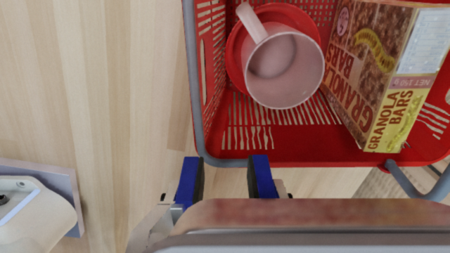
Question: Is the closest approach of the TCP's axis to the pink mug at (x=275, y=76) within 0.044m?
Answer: No.

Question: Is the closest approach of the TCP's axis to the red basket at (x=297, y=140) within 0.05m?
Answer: No.

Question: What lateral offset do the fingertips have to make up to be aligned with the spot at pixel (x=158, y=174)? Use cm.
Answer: 13.1 left

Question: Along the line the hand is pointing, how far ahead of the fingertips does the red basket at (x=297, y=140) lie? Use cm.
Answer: 11.7

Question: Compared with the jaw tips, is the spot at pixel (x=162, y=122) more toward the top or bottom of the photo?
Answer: Top.

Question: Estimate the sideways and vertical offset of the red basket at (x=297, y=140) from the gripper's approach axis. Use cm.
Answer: 8.7 right; 6.0 down

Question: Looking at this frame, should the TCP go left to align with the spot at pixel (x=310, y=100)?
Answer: No.

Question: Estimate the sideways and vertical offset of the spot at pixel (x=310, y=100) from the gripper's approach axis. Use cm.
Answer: 12.5 right; 4.2 down

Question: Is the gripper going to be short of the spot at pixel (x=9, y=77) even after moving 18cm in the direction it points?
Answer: Yes.

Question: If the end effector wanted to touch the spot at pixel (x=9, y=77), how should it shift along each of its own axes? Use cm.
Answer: 32.9 left; 1.8 down; 22.5 forward

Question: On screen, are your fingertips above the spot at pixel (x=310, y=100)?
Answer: No.

